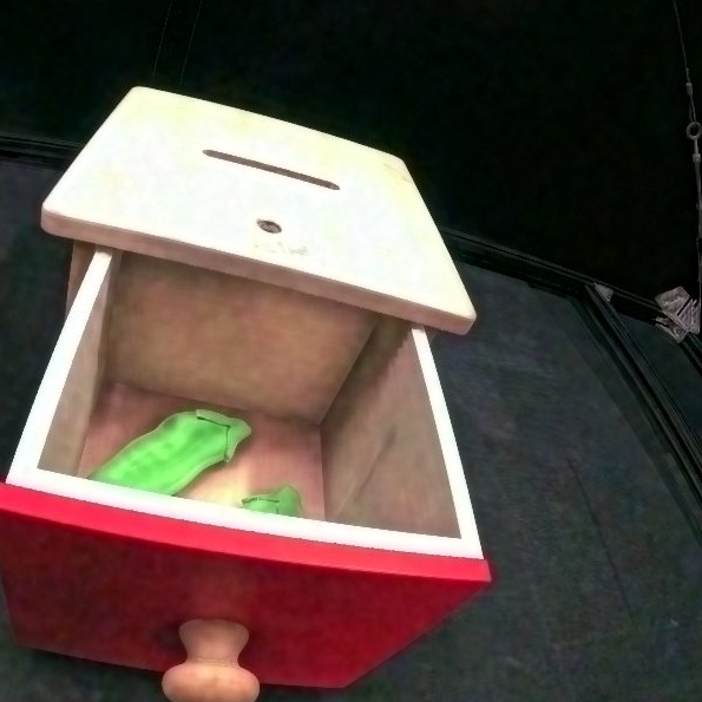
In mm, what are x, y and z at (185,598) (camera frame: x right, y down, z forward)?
(-37, 58, 122)

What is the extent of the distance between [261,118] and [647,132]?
1.282 feet

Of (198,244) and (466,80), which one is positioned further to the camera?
(466,80)

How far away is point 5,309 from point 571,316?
47.1 centimetres

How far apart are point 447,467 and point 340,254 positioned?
8.3cm

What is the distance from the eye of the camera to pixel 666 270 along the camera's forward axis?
59.6 centimetres

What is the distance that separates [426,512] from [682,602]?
0.256 metres

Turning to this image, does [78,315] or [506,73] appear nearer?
[78,315]

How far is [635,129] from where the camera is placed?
471mm

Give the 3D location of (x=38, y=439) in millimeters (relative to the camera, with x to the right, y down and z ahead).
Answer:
(-66, 19, 109)

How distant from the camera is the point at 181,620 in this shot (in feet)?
0.426

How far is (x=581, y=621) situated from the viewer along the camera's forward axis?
256mm

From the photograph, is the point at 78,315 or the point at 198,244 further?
the point at 198,244

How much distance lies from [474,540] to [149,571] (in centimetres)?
7.8

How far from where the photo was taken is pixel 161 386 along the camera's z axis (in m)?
0.241

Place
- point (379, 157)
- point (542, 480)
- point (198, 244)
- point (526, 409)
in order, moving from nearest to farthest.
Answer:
1. point (198, 244)
2. point (379, 157)
3. point (542, 480)
4. point (526, 409)

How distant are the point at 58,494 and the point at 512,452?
0.923ft

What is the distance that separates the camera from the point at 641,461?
388 mm

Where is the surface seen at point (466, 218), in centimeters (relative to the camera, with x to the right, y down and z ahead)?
(10.7, -12.0, 51.2)

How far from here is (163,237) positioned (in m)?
0.166

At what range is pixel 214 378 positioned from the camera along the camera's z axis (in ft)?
0.791

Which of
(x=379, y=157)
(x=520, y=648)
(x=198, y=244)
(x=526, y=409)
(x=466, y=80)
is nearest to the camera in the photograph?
(x=198, y=244)

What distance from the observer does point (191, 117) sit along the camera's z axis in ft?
0.821
